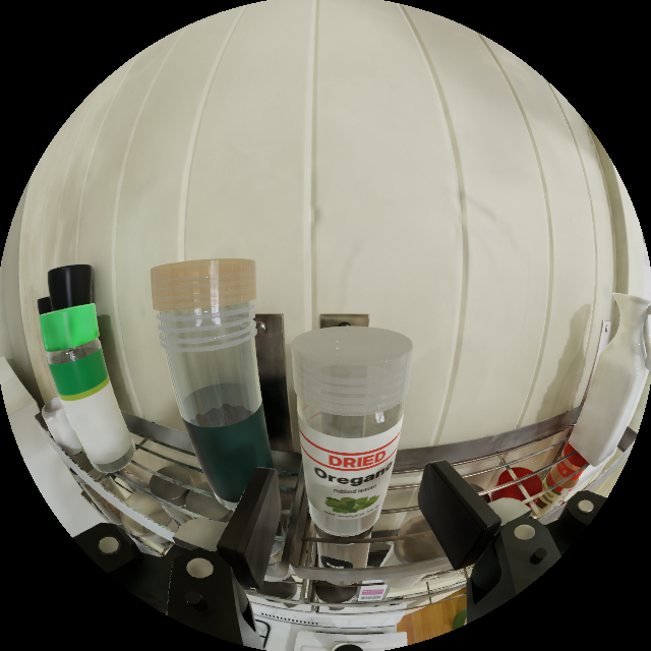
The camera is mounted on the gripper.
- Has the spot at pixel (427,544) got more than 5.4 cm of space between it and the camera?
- Yes
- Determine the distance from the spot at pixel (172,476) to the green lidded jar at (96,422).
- 8.9 cm
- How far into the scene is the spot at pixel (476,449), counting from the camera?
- 13.1 cm
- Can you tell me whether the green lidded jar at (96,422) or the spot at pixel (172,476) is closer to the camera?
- The green lidded jar at (96,422)
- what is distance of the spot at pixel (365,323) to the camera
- 11.8 cm
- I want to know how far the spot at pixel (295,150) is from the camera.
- 10.1 cm
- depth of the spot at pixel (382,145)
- 9.7 cm
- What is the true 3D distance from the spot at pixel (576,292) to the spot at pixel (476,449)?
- 15.3 cm
